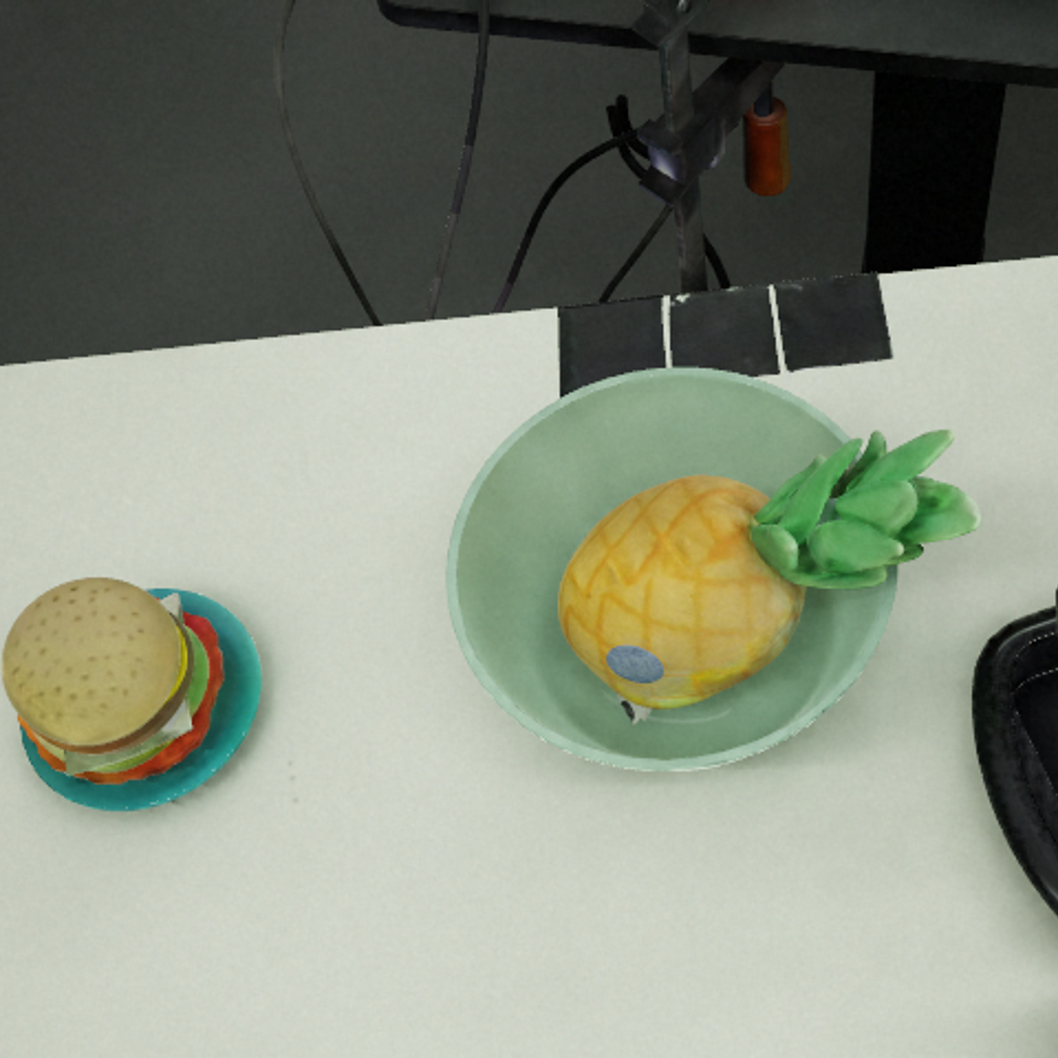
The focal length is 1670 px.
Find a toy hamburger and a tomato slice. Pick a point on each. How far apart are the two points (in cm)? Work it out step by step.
Toy hamburger: pixel (76, 691), depth ≈ 62.1 cm
Tomato slice: pixel (208, 704), depth ≈ 66.6 cm
Offset in the image plane ≈ 3.6 cm
Depth offset = 66.6 − 62.1 = 4.5 cm
Distance = √(offset in the image plane² + depth offset²) = √(3.6² + 4.5²) = 5.8 cm
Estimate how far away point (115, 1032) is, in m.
0.63
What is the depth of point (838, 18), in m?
0.81
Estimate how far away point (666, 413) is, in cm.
67.0
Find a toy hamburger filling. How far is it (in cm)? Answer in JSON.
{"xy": [73, 759], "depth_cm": 64.8}
